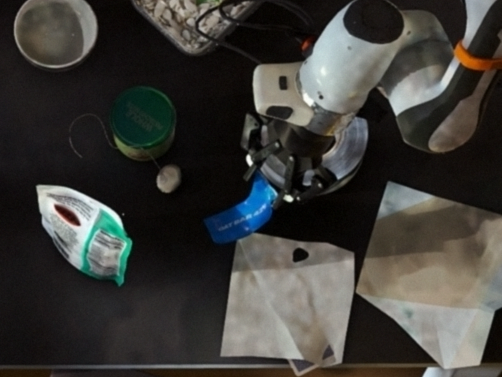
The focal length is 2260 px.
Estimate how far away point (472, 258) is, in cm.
301.1
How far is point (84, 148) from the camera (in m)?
3.073
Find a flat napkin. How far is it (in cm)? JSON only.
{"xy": [312, 294], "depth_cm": 299.3}
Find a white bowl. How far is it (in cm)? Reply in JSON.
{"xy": [46, 22], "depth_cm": 312.1}
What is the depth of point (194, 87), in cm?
310.4
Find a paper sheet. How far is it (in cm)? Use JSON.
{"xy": [427, 222], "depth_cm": 303.0}
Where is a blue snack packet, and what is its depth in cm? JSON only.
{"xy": [260, 199], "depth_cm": 290.1}
